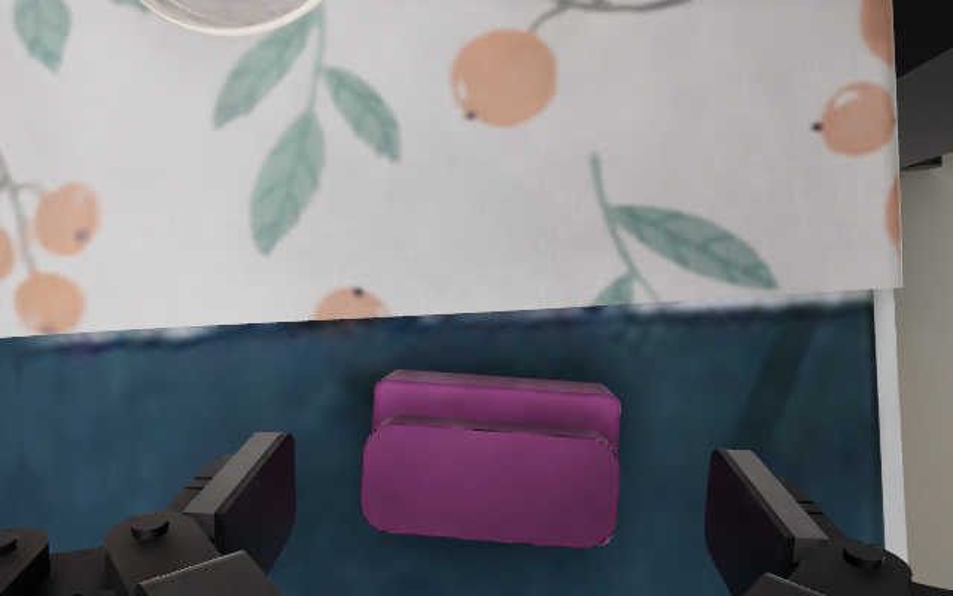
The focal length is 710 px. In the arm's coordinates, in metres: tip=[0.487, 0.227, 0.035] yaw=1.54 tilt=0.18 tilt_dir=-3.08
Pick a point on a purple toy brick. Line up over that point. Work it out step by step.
Purple toy brick: at (451, 486)
Where the gripper would land: (499, 463)
Gap right in the picture ~ -0.011 m
Gap up in the picture ~ -0.005 m
Picture right, in the arm's axes = (cos(yaw), sin(yaw)) = (cos(1.54), sin(1.54)) = (0.031, 1.000)
Picture up, in the arm's axes = (-sin(yaw), cos(yaw)) = (-1.000, 0.031)
Move = gap right * picture right + gap up * picture up = -0.011 * (0.031, 1.000) + (-0.005) * (-1.000, 0.031) = (0.005, -0.011) m
Target = tip + move = (0.487, 0.227) + (0.005, -0.011) = (0.492, 0.216) m
Distance to move = sqrt(0.005**2 + (-0.011)**2) = 0.012 m
Lined up before the move (within 0.02 m)? 0.012 < 0.02, so yes
